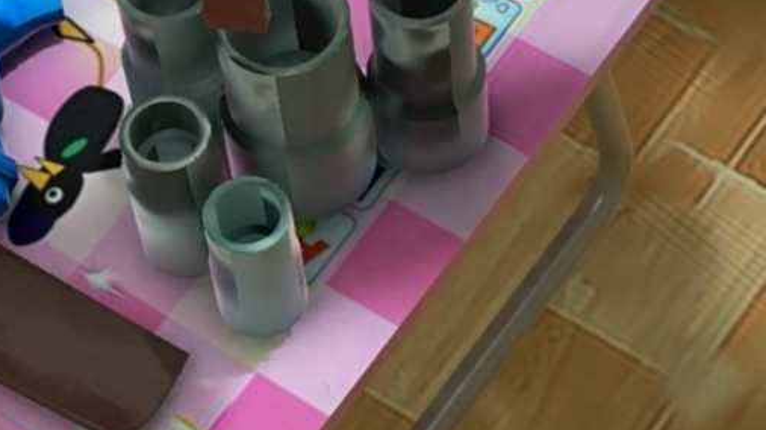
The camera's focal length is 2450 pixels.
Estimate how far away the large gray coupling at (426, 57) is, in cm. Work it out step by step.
Real size ≈ 4.2 cm
Opposite edges: (366, 63), (482, 53)
Size in pixels = √((482 - 366)² + (63 - 53)²) = 116 px
Depth = focal length · real size / size in pixels = 2450 · 4.2 / 116 = 88.7 cm
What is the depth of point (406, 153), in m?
0.91
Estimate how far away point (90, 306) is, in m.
0.90
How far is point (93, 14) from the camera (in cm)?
97.4
